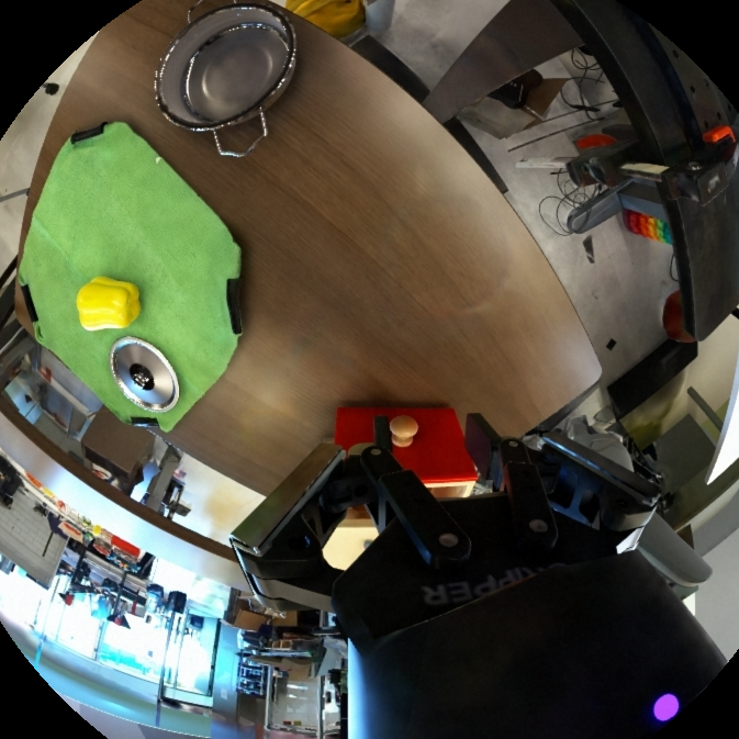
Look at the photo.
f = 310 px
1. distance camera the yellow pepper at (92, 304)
7.1 inches
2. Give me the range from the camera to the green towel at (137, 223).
7.4 inches
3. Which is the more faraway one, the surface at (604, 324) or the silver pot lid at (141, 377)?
the surface at (604, 324)
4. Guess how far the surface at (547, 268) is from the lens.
8.7 inches
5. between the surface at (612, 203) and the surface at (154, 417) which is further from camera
the surface at (612, 203)
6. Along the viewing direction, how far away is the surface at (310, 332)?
10.1 inches
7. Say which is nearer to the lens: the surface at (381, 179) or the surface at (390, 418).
the surface at (381, 179)
